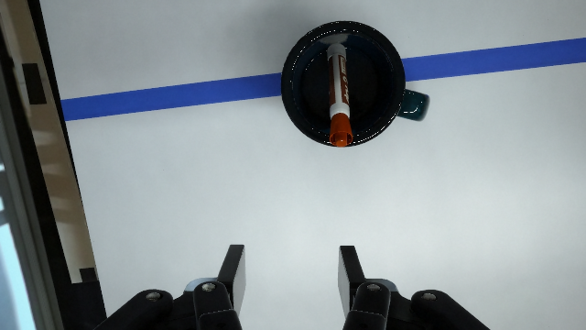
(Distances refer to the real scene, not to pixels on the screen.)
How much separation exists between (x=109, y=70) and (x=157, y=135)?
0.284 ft

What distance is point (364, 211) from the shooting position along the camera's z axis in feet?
1.521

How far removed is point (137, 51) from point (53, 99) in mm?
977

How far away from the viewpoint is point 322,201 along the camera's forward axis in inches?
18.32

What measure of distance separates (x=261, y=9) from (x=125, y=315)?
1.194 feet

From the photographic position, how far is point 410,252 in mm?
468

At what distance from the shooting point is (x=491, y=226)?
1.493ft

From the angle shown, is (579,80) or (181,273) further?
(181,273)

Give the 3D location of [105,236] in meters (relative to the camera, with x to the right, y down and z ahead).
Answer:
(-0.220, 0.083, 0.495)

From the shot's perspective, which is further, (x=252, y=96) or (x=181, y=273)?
(x=181, y=273)

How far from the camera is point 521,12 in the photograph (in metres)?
0.413

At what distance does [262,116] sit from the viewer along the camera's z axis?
0.454 m

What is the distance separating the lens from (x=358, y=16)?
0.427 m

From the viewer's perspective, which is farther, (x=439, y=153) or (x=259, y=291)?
(x=259, y=291)

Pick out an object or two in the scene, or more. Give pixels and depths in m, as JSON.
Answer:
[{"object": "red brown marker", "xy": [335, 104], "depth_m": 0.359}]

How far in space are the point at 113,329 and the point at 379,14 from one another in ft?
1.266

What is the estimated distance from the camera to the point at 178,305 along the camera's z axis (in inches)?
5.92

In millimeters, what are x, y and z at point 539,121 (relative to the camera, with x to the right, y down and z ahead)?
(253, -45, 431)
